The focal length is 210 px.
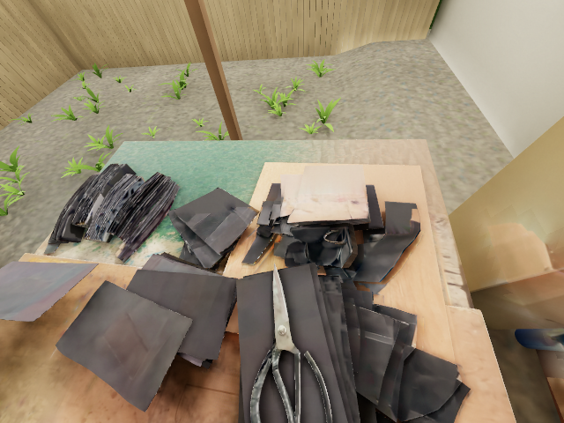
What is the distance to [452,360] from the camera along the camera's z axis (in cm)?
36.2

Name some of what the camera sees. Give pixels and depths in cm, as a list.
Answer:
- steel scissors (279, 336): 31.7 cm
- pale pink sheet (333, 187): 40.2 cm

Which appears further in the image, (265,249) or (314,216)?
(265,249)

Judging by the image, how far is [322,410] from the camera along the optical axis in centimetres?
27.1

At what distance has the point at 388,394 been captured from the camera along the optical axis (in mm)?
330

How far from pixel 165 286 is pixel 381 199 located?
541 mm

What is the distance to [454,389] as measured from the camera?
1.098 ft

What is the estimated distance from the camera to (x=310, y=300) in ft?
1.14

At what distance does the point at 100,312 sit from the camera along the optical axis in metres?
0.42

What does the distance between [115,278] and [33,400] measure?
0.23 meters

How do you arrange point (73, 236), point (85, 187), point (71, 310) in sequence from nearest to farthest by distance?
point (71, 310), point (73, 236), point (85, 187)

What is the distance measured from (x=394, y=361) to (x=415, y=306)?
0.11 metres

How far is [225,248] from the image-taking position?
0.49 metres

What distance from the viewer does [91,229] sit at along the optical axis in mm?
558

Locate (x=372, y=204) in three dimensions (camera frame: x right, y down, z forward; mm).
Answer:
(215, -16, 510)

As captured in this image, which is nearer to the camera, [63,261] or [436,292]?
[436,292]

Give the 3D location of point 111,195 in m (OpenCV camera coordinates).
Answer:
(-0.491, -0.047, 0.616)

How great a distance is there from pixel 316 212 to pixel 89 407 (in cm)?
52.1
